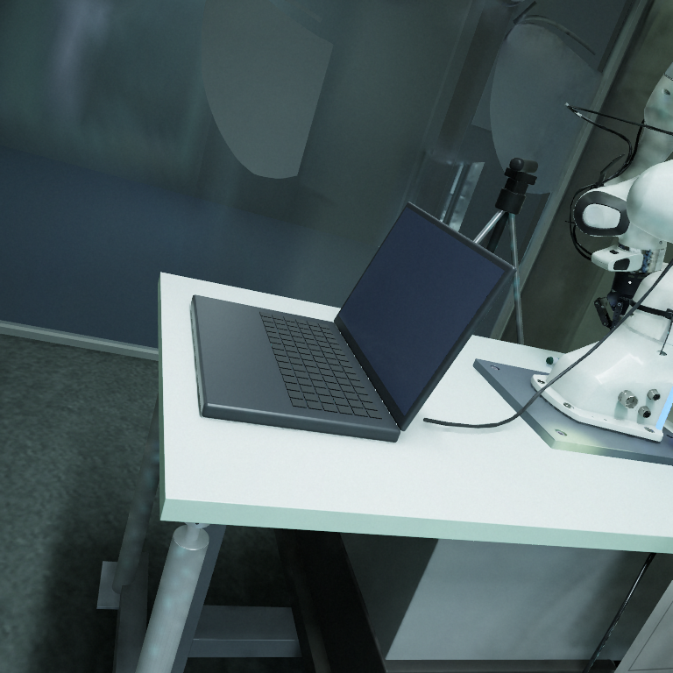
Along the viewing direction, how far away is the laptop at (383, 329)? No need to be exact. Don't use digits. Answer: Eighty-five centimetres.
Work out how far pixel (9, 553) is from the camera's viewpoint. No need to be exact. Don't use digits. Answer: One hundred thirty centimetres.
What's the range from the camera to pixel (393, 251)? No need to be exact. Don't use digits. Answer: Ninety-three centimetres.
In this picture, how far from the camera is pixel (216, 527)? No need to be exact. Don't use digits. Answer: Eighty-eight centimetres.
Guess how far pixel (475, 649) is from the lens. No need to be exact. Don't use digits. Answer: Eighty-three centimetres.
